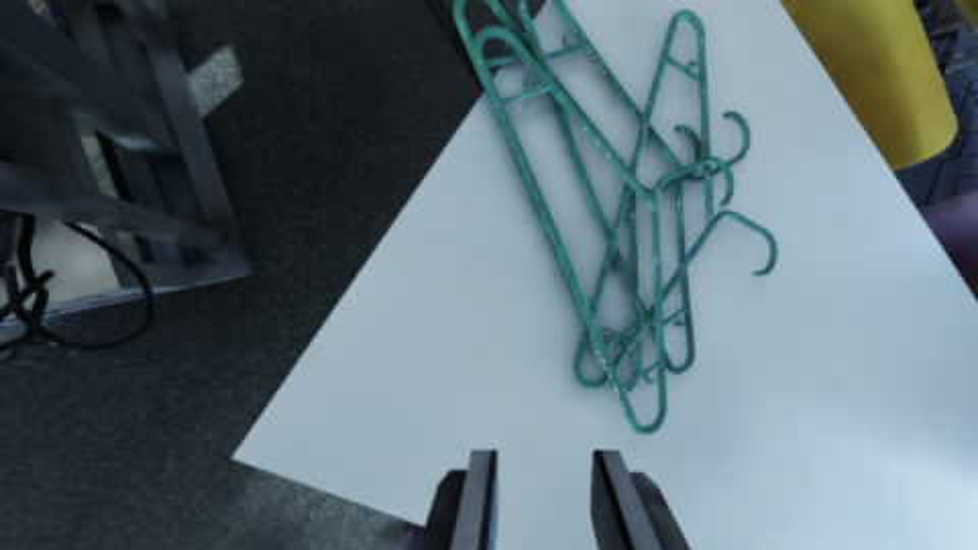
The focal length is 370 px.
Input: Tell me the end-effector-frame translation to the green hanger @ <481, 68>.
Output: Left: 4.1 centimeters, up: 17.7 centimeters, forward: 27.5 centimeters.
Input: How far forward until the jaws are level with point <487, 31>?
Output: 28.4 centimeters.
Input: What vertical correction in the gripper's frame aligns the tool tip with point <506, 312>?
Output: Down: 3.7 centimeters.
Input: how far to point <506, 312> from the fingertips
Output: 25.8 centimeters.
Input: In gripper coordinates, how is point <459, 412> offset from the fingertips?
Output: Left: 6.4 centimeters, down: 12.2 centimeters, forward: 21.8 centimeters.
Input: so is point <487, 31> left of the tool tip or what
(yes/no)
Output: Yes.
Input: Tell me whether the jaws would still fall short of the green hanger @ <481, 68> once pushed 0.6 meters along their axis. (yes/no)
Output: No.
